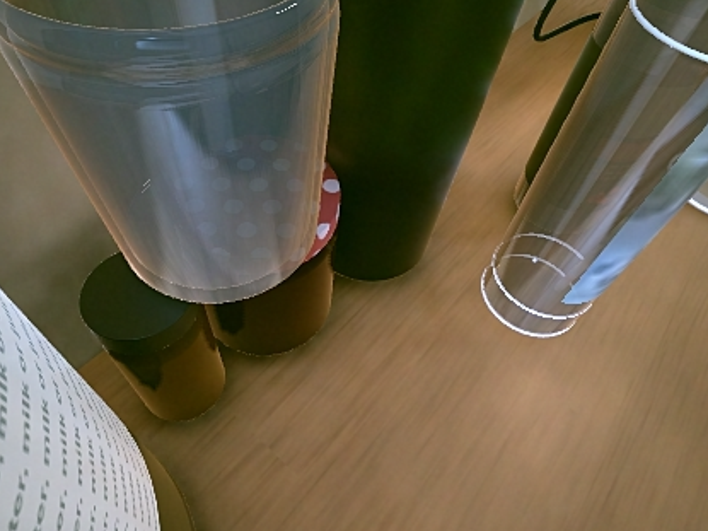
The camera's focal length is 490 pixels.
Q1. Checking: how far is the spot at pixel 625,344 from my camera right now?
A1. Around 0.263 metres.

Q2. Depth to the spot at pixel 326,410, please.
A2. Looks like 0.228 metres.

Q3. Find the real distance, not the image one, between the spot at pixel 326,410 and the spot at pixel 451,494.
A3. About 0.064 metres, straight-line.

Q4. I need to know: is the spot at pixel 451,494 nearer the camera than the spot at pixel 101,509 is? (yes/no)
A4. no

Q5. What's the spatial distance between the spot at pixel 599,391 and the spot at pixel 703,376?
A5. The distance is about 0.059 metres.

Q6. How much distance separates the camera from the spot at pixel 150,525?
A6. The camera is 0.123 metres from the spot at pixel 150,525.

Q7. i need the depth for the spot at pixel 703,376
A7. The depth is 0.256 metres.

Q8. The spot at pixel 599,391 is less than 0.6 metres from camera, true? (yes/no)
A8. yes

